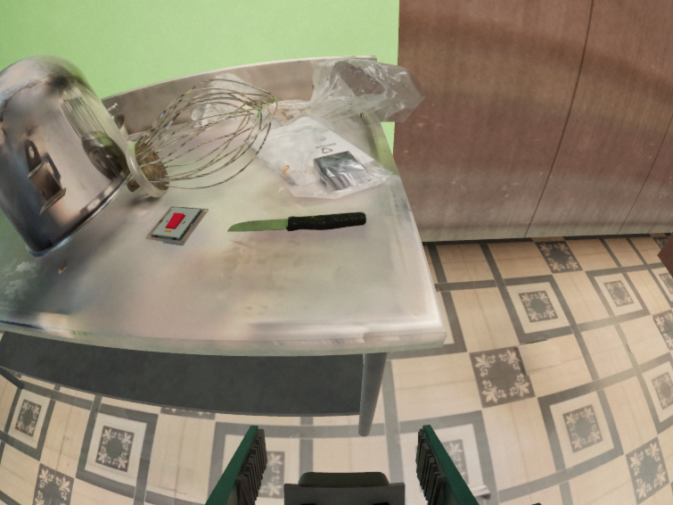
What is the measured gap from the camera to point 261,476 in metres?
0.133

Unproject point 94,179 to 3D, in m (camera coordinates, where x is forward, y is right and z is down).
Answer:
(0.471, -0.445, -0.133)

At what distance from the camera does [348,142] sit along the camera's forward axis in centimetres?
66.9

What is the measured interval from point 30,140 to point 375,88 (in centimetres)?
73.2

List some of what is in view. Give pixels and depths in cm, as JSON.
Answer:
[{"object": "black handled knife", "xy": [352, 221], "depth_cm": 47.9}, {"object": "crumpled clear plastic bag", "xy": [393, 94], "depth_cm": 71.4}, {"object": "wire whisk", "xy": [152, 181], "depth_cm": 50.8}, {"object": "plastic parts bag", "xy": [307, 153], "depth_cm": 63.4}]

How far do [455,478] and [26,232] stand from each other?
731 mm

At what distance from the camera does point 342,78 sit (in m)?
0.700

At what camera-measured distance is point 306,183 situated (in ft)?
1.849

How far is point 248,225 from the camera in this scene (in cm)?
48.6

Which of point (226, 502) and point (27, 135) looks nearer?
point (226, 502)

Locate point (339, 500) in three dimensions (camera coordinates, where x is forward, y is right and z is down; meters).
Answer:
(0.057, 0.001, 0.055)

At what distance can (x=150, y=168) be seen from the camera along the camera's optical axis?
1.748 feet

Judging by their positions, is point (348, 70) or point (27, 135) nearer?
point (27, 135)

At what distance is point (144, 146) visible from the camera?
21.30 inches

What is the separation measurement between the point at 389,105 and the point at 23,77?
0.791 meters

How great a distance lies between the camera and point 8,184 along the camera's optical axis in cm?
35.0

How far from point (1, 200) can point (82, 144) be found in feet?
0.667

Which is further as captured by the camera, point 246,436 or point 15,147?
point 15,147
